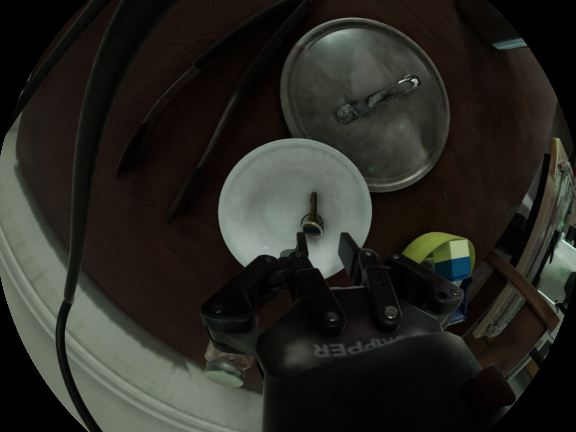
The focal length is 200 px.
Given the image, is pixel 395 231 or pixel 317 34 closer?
pixel 317 34

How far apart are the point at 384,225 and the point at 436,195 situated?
0.08m

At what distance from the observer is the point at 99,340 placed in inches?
7.96

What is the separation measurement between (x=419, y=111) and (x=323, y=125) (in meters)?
0.11

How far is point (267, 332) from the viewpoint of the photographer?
2.73 inches

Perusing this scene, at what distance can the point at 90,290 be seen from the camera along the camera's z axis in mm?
251

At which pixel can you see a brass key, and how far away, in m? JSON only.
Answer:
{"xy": [313, 221], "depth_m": 0.201}

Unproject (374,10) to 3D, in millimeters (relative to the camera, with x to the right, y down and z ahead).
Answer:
(97, -230, 127)

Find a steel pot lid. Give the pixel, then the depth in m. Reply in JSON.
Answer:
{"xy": [364, 113], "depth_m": 0.162}

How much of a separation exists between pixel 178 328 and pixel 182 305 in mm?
69

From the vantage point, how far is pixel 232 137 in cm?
18.1

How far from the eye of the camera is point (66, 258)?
23.6 cm

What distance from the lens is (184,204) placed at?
0.19 meters

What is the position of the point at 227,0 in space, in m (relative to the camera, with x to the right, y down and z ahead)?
(-0.067, -0.238, 0.125)

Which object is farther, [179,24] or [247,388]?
[247,388]

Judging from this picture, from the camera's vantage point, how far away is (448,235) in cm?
17.8

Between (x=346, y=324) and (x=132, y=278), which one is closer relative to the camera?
(x=346, y=324)

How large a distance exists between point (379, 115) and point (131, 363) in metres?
0.53

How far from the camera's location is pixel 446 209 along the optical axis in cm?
20.5
